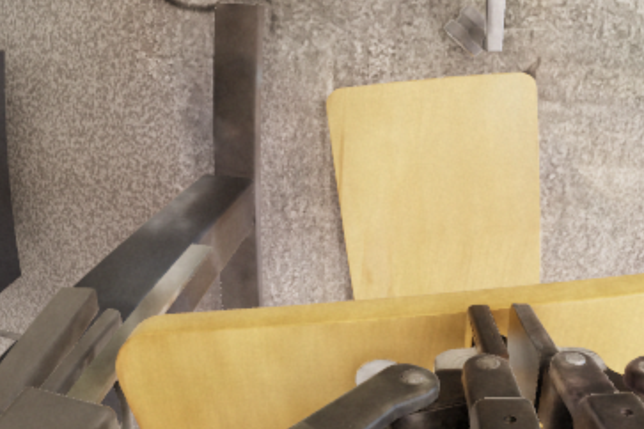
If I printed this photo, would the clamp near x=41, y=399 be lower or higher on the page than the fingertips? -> Lower.
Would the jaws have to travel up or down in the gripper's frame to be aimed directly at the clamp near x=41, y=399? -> Down.
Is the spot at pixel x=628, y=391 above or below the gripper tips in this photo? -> Below.
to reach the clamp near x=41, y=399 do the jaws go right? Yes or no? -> No.
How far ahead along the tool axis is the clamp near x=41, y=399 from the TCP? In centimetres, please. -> 1.5 cm.
